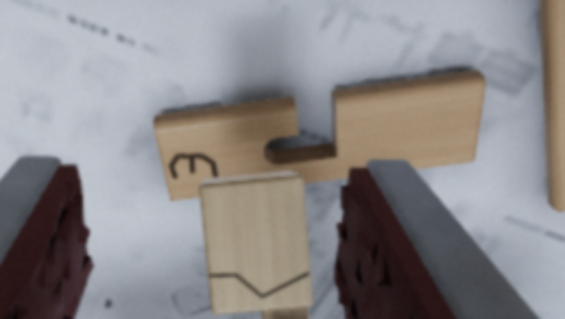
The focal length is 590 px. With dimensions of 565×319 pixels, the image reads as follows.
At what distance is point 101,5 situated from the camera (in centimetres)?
15.5

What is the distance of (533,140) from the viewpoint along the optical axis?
0.639 ft

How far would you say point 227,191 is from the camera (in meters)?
0.109

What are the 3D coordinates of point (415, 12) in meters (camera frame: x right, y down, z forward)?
(0.034, -0.038, 0.168)

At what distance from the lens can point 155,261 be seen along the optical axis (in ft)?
0.667

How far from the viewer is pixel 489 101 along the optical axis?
18.5cm

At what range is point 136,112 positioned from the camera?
17.2 centimetres

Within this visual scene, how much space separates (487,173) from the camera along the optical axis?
0.200 m

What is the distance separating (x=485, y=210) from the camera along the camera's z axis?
0.208 m

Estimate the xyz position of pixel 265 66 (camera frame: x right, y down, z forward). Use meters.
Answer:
(-0.006, -0.025, 0.170)

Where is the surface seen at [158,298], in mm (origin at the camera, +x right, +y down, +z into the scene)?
(-47, 52, 213)

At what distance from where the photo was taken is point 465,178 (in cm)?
19.9
